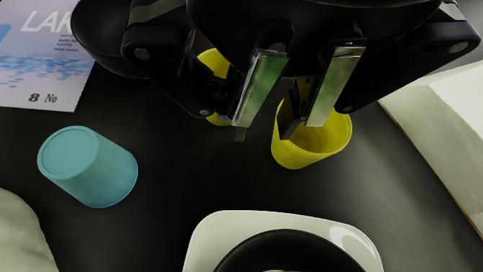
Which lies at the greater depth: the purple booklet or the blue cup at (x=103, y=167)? purple booklet
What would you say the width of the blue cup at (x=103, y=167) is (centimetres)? 6
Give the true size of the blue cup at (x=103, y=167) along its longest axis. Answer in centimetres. 10
